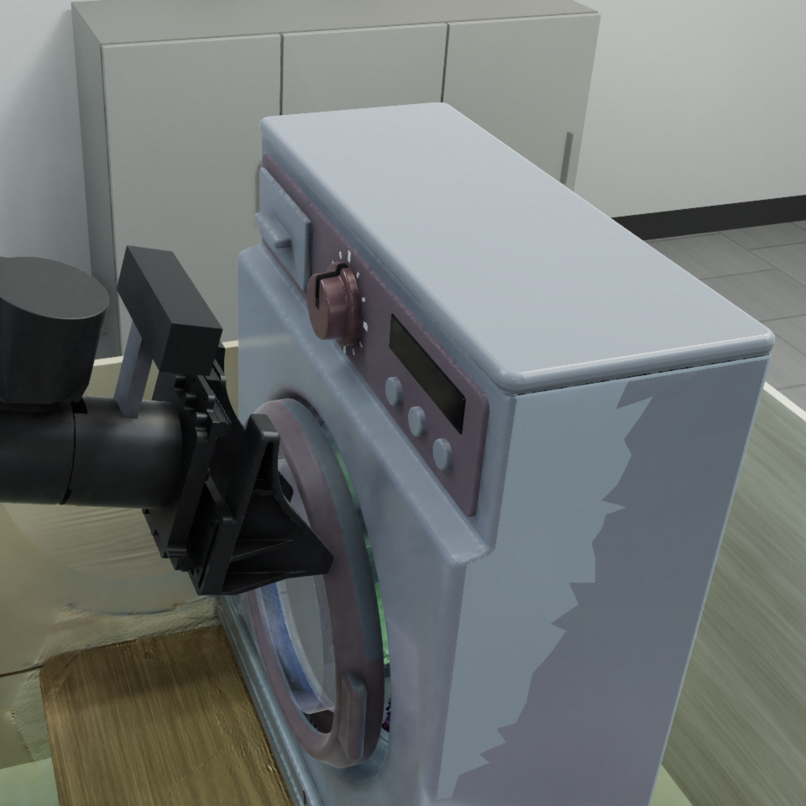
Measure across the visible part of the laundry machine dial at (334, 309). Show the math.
Actual size ≈ 4.6 cm
Edge pixels: (330, 264), (338, 342)
Apparent size = sqrt((338 - 330)^2 + (342 - 264)^2) = 78 px
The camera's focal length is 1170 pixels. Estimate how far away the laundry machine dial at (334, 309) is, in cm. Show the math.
Depth = focal length * actual size / apparent size = 1170 * 4.6 / 78 = 69.0 cm
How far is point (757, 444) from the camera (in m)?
0.904
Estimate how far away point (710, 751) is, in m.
1.024
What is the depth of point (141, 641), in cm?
104.9
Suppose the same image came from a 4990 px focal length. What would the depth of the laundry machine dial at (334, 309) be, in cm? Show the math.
Depth = focal length * actual size / apparent size = 4990 * 4.6 / 78 = 294.3 cm
